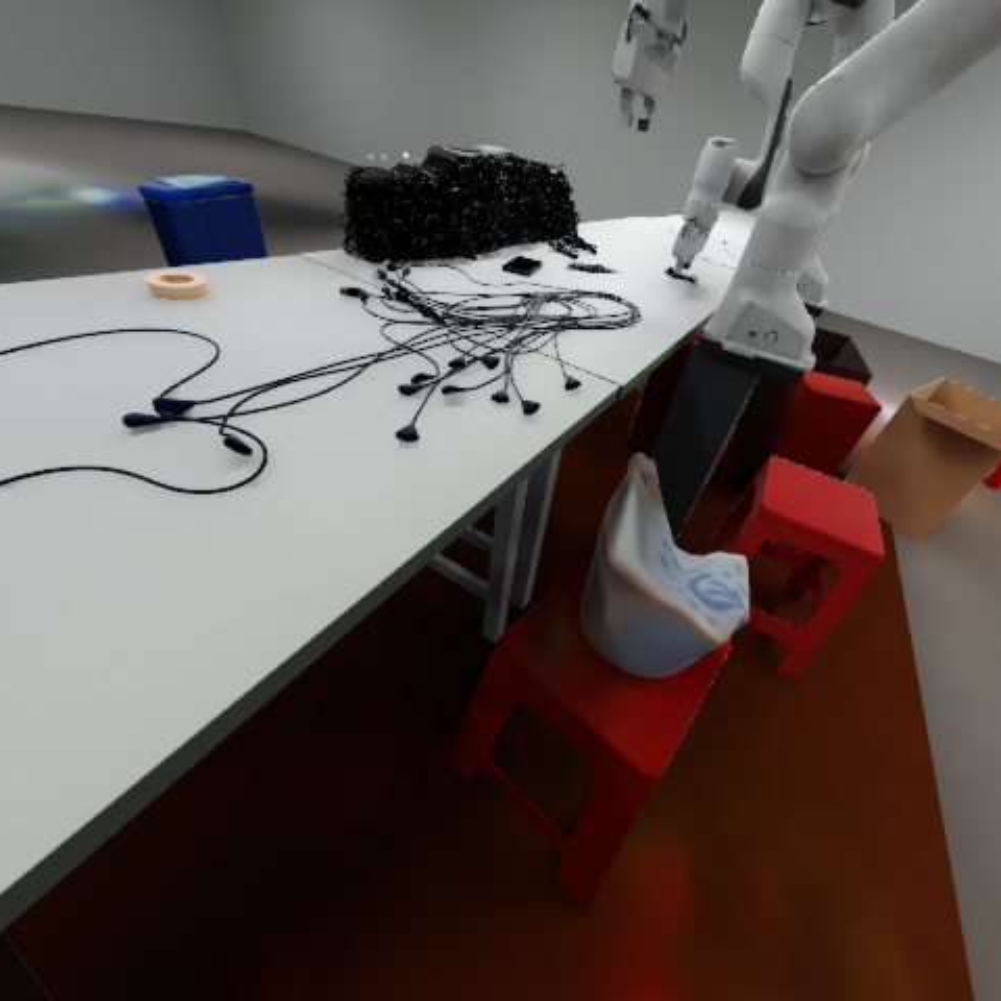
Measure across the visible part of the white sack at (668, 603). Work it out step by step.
True size ≈ 19.5 cm
Edges: (600, 530), (713, 650)
Size in pixels = sqrt((713 - 600)^2 + (650 - 530)^2) = 165 px
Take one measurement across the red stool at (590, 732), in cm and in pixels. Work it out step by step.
True size ≈ 28.6 cm
Edges: (484, 672), (662, 773)
Size in pixels = sqrt((662 - 484)^2 + (773 - 672)^2) = 205 px
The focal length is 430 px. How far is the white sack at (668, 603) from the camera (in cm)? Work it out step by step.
Depth = focal length * true size / size in pixels = 430 * 19.5 / 165 = 50.8 cm
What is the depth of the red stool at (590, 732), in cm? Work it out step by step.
Depth = focal length * true size / size in pixels = 430 * 28.6 / 205 = 60.0 cm
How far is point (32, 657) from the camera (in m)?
0.247
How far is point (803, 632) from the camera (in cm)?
109.6
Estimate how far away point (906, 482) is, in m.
1.750
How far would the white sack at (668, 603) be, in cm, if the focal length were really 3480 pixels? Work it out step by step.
Depth = focal length * true size / size in pixels = 3480 * 19.5 / 165 = 411.3 cm
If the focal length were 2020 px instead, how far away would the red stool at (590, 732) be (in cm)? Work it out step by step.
Depth = focal length * true size / size in pixels = 2020 * 28.6 / 205 = 281.8 cm
